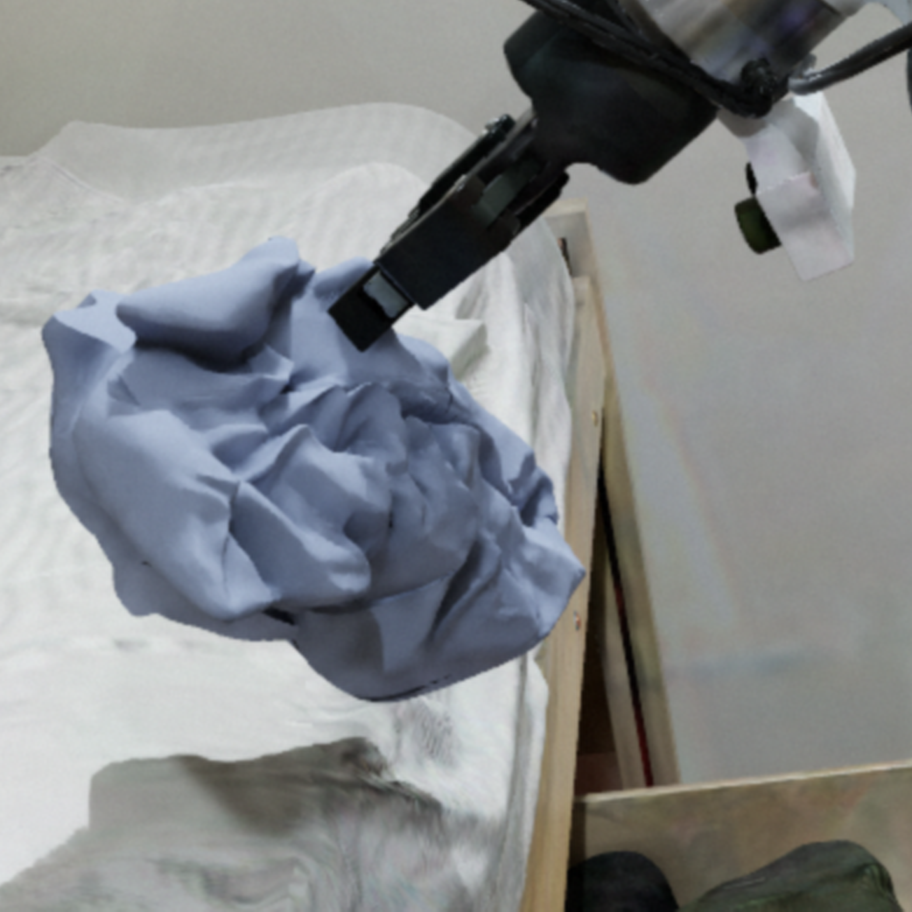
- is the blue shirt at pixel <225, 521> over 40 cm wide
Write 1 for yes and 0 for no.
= 0
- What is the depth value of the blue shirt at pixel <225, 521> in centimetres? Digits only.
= 96.4
